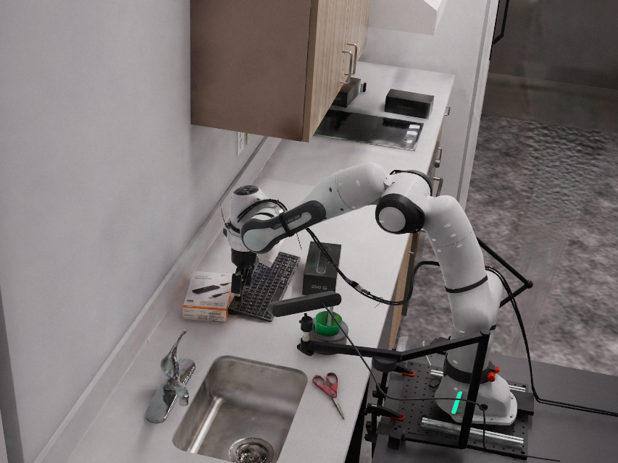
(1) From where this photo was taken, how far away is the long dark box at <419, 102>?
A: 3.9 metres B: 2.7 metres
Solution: A: 3.9 metres
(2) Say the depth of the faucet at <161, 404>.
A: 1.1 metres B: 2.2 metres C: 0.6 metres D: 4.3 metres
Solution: B: 2.2 metres
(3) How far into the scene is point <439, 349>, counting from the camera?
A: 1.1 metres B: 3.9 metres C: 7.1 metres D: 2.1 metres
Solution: D: 2.1 metres
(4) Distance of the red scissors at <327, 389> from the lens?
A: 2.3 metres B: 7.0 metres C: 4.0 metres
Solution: A: 2.3 metres
